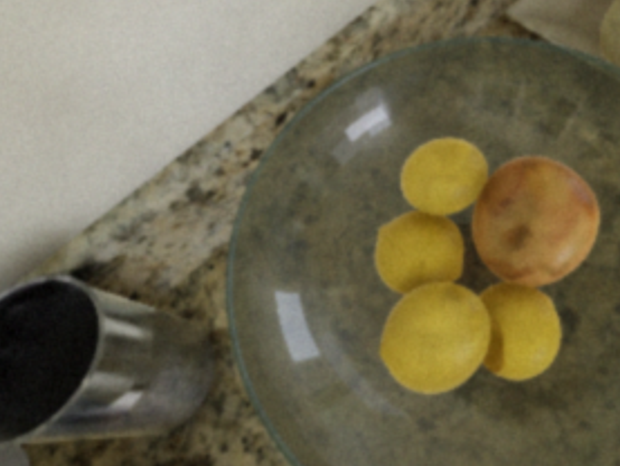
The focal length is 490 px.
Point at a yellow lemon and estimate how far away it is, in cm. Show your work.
Pixel: (426, 182)
Edges: (400, 176), (487, 176)
Span in pixels = 487 - 400 = 87 px
Real span ≈ 5.7 cm
Depth = focal length × real span / span in pixels = 490 × 5.7 / 87 = 32.1 cm
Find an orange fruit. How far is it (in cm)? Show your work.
Pixel: (518, 204)
Edges: (487, 266), (579, 175)
Span in pixels = √((579 - 487)² + (266 - 175)²) = 129 px
Real span ≈ 8.0 cm
Depth = focal length × real span / span in pixels = 490 × 8.0 / 129 = 30.4 cm
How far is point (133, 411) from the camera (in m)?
0.29
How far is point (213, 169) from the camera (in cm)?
34.0
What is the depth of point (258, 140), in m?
0.35
